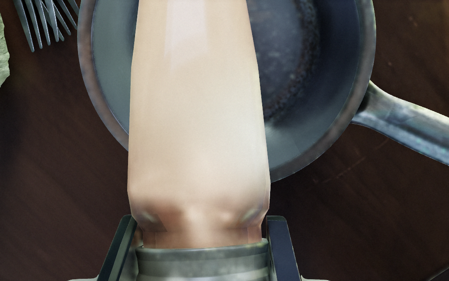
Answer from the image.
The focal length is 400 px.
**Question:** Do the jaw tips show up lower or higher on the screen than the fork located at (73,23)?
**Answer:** Lower.

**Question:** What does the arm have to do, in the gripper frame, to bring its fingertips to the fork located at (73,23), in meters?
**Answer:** Left: 0.094 m, up: 0.052 m, forward: 0.161 m.

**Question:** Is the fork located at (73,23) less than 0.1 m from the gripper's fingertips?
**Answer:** No.

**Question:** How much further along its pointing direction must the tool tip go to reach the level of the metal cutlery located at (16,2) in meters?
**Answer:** 0.171 m.

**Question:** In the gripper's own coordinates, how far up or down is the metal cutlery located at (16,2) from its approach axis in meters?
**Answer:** Up: 0.064 m.

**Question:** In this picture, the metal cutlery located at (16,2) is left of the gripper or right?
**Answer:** Left.

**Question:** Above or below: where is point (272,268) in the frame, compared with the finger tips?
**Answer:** Below.

